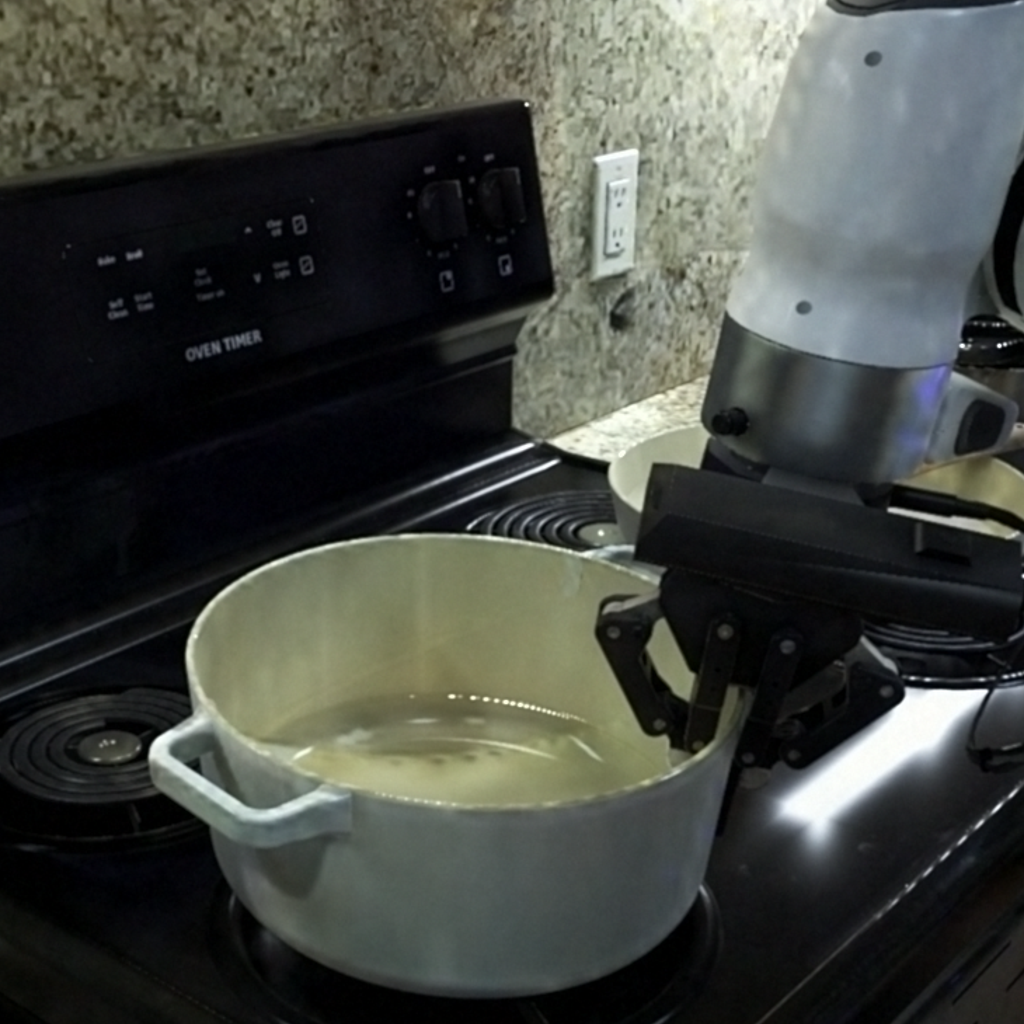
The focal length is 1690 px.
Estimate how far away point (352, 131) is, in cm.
121.2
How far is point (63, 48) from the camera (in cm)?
112.0
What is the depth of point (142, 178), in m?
1.076
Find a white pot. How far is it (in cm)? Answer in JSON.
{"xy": [397, 725], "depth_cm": 85.3}
